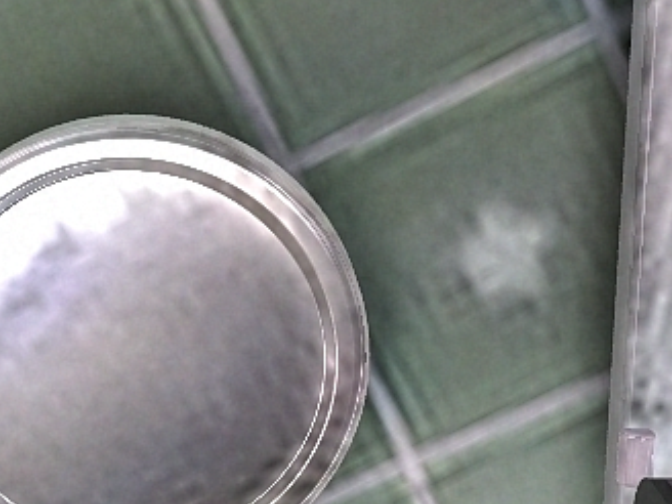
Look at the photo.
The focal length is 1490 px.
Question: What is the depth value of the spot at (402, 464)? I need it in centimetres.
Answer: 22.6 cm.

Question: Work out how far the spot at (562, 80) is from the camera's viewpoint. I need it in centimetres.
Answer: 21.4 cm.

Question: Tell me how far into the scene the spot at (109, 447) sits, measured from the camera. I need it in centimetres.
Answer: 20.7 cm.

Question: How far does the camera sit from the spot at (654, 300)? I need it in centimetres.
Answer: 21.3 cm.

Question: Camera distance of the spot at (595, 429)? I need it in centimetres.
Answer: 22.7 cm.

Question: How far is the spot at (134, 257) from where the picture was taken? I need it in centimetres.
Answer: 20.1 cm.

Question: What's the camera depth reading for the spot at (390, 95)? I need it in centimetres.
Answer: 21.3 cm.

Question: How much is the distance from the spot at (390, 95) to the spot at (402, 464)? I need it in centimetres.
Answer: 5.6 cm.

